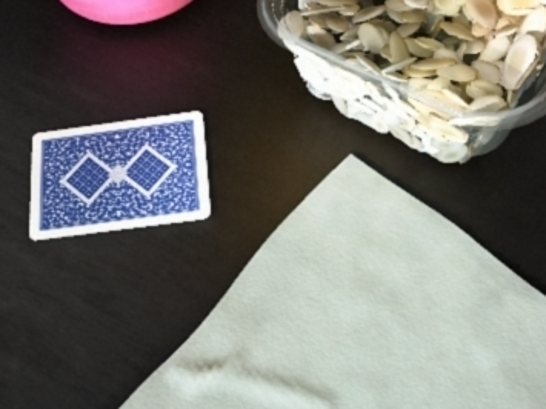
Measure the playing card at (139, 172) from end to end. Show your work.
True size ≈ 8.8 cm
Edge pixels: (31, 186), (205, 164)
Size in the image = √((205 - 31)² + (186 - 164)²) = 175 px
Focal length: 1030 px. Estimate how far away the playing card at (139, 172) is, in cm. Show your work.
Distance = focal length · true size / size in the image = 1030 · 8.8 / 175 = 51.8 cm
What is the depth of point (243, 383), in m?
0.43
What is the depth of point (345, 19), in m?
0.48
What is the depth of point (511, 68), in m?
0.45
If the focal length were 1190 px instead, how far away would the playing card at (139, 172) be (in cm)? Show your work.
Distance = focal length · true size / size in the image = 1190 · 8.8 / 175 = 59.8 cm
